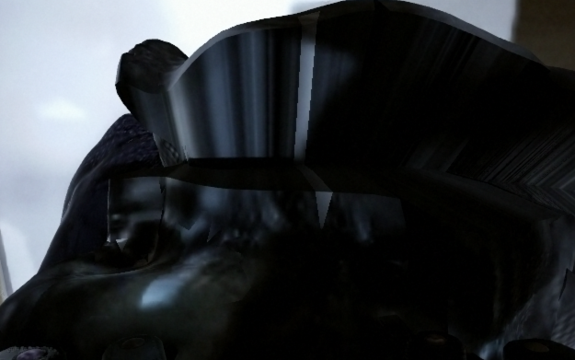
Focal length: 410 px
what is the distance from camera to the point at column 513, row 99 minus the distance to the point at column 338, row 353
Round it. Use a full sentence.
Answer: The depth offset of the point at column 513, row 99 relative to the point at column 338, row 353 is 6 cm.
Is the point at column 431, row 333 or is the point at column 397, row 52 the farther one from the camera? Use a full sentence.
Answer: Depth comparison of the point at column 431, row 333 and the point at column 397, row 52: the farther is the point at column 397, row 52.
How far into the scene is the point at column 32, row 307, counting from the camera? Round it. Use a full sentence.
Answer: Measured from the camera, the point at column 32, row 307 is 10 cm away.
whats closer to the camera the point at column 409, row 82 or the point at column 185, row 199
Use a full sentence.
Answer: Comparing how far the point at column 409, row 82 and the point at column 185, row 199 are from the camera, the nearer is the point at column 185, row 199.
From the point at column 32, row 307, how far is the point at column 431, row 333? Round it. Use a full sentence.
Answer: The straight-line distance between the point at column 32, row 307 and the point at column 431, row 333 is 9 cm.
